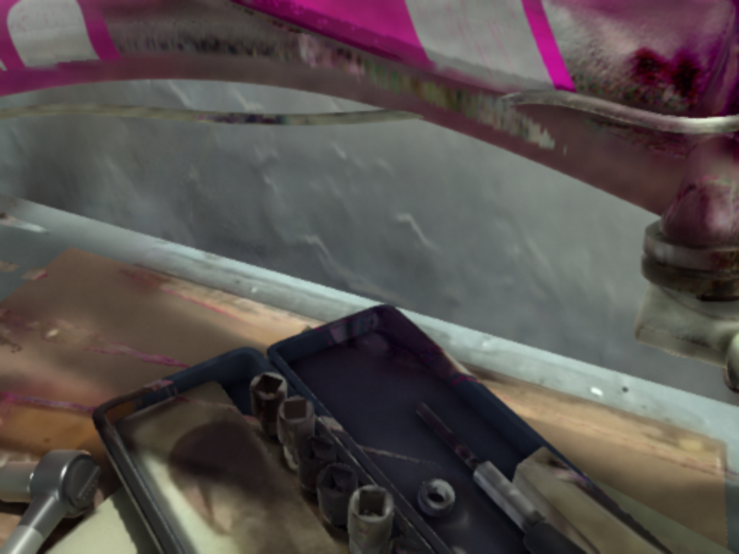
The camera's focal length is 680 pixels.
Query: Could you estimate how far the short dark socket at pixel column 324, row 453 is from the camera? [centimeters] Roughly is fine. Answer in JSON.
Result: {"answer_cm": 37}
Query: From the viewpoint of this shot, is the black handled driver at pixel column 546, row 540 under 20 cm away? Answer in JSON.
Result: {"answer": false}
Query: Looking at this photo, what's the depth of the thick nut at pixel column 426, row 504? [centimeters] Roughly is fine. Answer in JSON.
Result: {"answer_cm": 36}
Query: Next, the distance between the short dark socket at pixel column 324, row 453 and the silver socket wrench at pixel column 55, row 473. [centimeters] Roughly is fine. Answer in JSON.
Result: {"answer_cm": 14}
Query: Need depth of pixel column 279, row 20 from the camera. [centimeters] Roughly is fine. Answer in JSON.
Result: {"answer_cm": 25}
